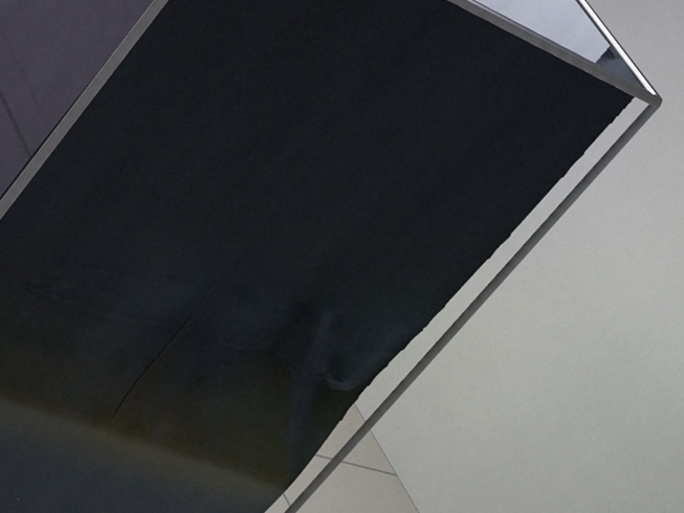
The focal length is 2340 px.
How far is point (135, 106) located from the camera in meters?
4.235

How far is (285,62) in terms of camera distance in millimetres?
4300

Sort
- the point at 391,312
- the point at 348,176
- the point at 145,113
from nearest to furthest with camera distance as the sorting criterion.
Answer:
the point at 145,113
the point at 348,176
the point at 391,312

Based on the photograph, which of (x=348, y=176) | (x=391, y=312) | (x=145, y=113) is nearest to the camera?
(x=145, y=113)

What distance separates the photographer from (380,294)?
188.37 inches

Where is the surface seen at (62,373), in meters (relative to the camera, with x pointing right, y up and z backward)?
(-0.551, -0.230, -4.606)

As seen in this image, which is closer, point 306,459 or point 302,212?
point 302,212

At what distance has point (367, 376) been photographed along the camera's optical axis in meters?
4.962

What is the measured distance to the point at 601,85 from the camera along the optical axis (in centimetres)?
462.8

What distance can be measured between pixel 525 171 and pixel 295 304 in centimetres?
53.1

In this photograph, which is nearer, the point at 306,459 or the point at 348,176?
the point at 348,176

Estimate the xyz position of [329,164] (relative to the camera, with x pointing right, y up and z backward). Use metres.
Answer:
(-0.024, 0.176, -4.504)

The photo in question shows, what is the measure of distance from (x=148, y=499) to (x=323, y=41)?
1.185 metres

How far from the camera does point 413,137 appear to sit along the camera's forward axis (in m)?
4.530

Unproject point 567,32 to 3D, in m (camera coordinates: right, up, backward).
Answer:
(0.465, 0.462, -4.877)

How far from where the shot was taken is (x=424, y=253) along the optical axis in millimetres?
4760

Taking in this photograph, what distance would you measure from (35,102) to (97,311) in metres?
0.438

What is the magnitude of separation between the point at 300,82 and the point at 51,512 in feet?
3.745

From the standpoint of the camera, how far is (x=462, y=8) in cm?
435.8

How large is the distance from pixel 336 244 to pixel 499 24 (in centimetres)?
57.6

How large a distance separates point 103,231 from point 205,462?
0.733 m

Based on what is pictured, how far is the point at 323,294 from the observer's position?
472.9cm

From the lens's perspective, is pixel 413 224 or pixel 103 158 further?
pixel 413 224
